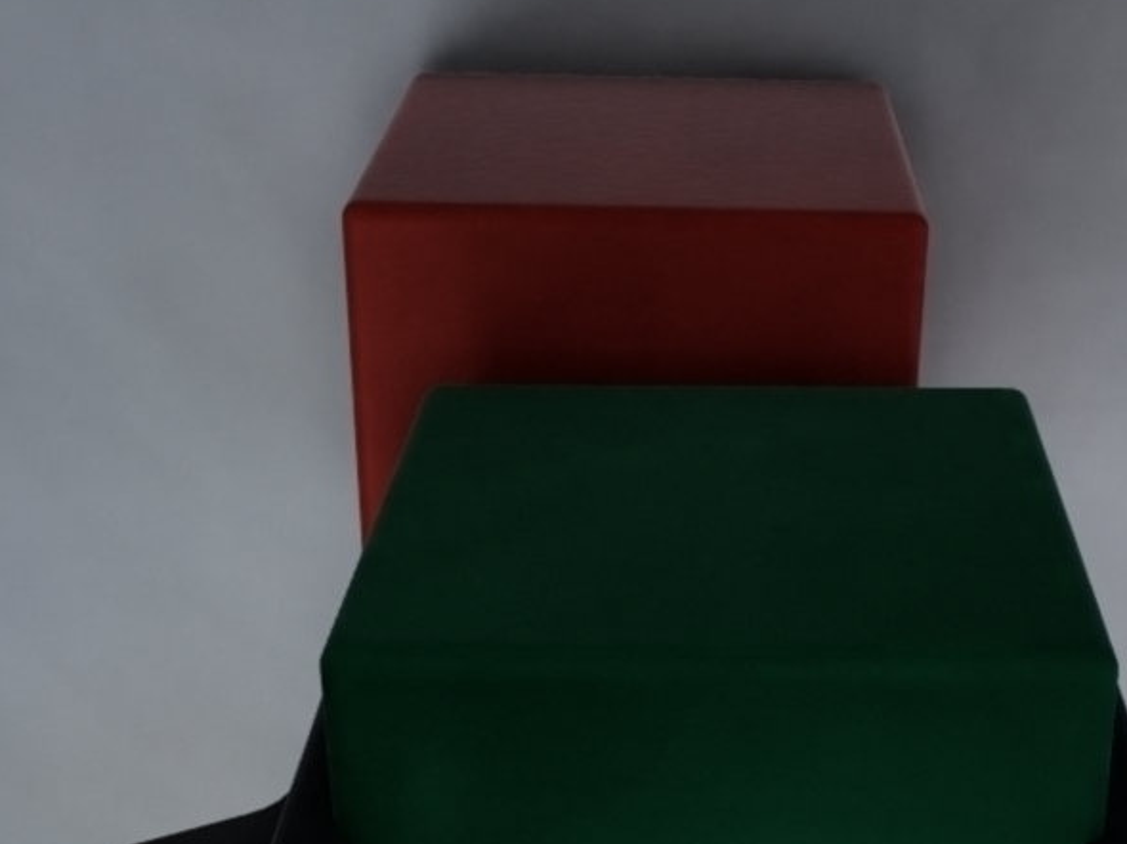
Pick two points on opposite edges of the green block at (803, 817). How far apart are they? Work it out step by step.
Actual span ≈ 4.9 cm
Endpoints: (332, 813), (1103, 820)
Span in the image = sqrt((1103 - 332)^2 + (820 - 813)^2) = 771 px
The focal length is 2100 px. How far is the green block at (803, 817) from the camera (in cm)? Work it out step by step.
Distance from the camera = focal length * actual span / span in the image = 2100 * 4.9 / 771 = 13.3 cm
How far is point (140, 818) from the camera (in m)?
0.26
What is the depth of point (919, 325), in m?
0.18
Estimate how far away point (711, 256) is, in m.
0.18
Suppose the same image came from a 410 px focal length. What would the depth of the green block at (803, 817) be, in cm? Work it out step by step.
Distance from the camera = focal length * actual span / span in the image = 410 * 4.9 / 771 = 2.6 cm
